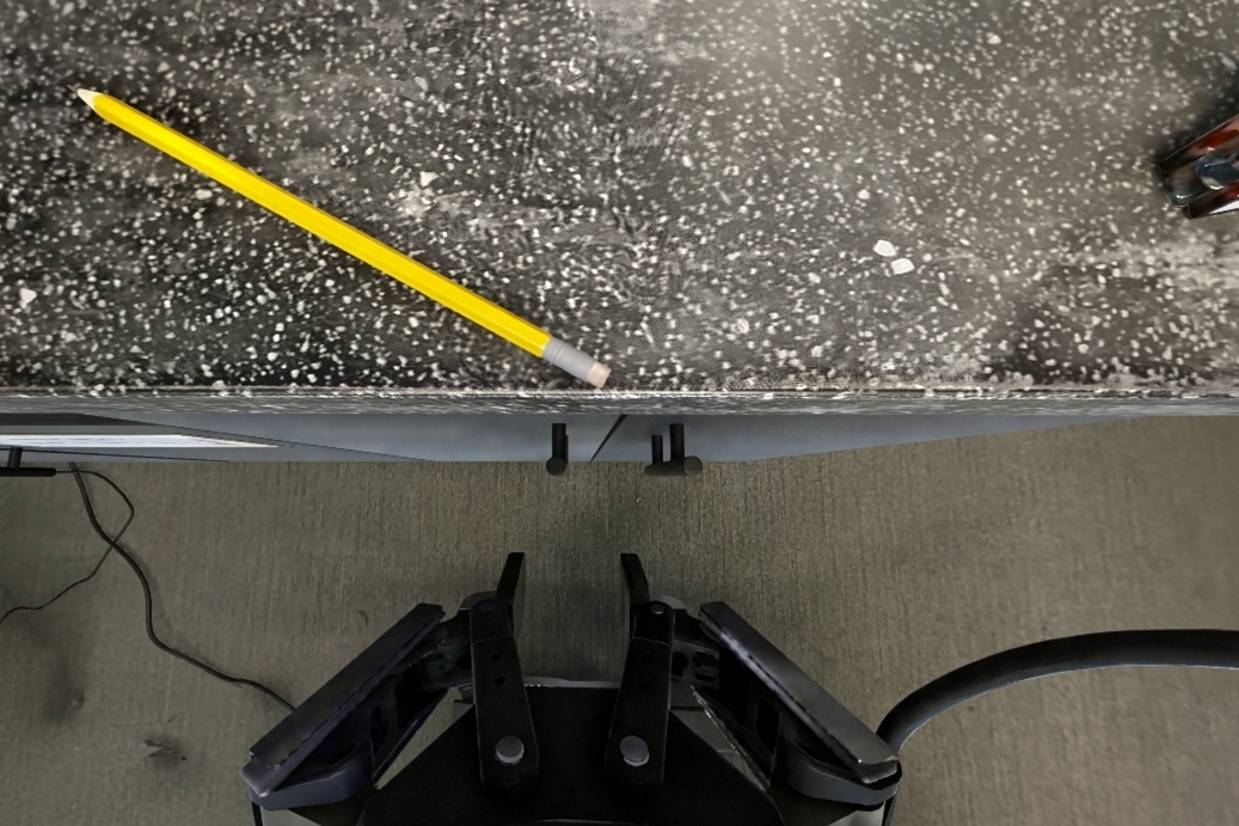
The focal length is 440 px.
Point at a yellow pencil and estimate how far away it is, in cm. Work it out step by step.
Pixel: (520, 331)
Endpoints: (67, 84), (606, 379)
Size in the image = sqrt((606 - 67)^2 + (379 - 84)^2) = 614 px
Real size: about 18.9 cm
Distance from the camera = focal length * real size / size in the image = 440 * 18.9 / 614 = 13.5 cm
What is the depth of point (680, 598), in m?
0.945
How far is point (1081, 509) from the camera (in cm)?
96.0
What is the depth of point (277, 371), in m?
0.130
